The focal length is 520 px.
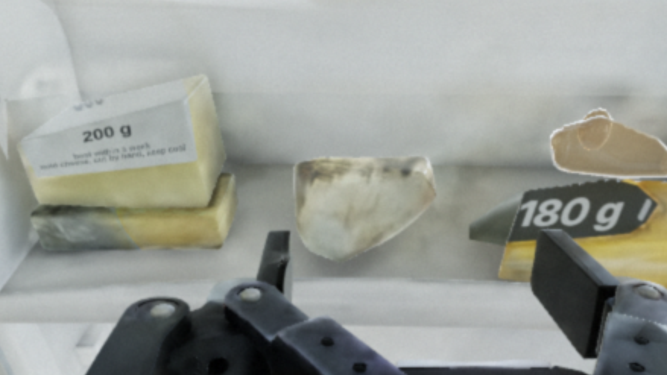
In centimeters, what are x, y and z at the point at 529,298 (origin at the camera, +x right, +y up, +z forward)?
(7.8, -4.4, 20.7)

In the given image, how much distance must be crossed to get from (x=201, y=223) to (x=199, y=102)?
0.190 feet

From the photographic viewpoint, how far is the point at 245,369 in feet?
0.371

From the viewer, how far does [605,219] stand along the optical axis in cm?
21.5

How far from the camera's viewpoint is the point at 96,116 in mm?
211

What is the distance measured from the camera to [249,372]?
114 mm

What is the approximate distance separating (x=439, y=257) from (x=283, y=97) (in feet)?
0.397

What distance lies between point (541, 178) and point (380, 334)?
0.552 feet

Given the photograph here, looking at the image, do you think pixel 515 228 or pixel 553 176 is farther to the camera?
pixel 553 176

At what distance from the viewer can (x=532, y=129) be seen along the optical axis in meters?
0.293

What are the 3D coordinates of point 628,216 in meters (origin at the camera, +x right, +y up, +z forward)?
(0.120, -0.012, 0.213)

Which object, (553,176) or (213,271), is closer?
(213,271)

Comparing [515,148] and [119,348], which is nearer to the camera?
[119,348]

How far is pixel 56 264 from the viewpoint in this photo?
230mm

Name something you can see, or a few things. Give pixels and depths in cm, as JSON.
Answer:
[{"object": "small wrapped cheese", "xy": [335, 219], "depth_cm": 22.0}]

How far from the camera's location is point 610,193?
22.6 centimetres

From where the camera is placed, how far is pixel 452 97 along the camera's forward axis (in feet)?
0.930

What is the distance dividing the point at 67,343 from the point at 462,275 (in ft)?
0.823
